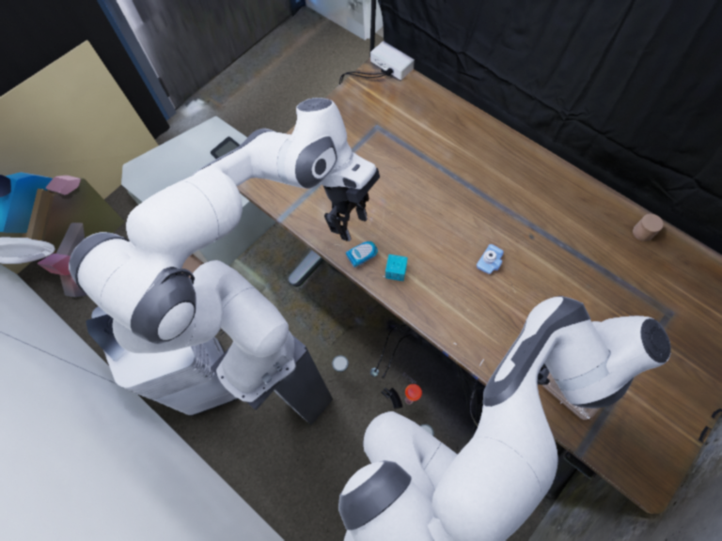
| the white power box at (x=404, y=65) distance from point (x=640, y=39) | 72 centimetres |
| the white power box at (x=404, y=65) depth estimate | 177 centimetres |
| the teal toy phone at (x=355, y=256) camera distance | 151 centimetres |
| the teal block at (x=399, y=266) to the teal toy phone at (x=355, y=256) dist | 13 centimetres |
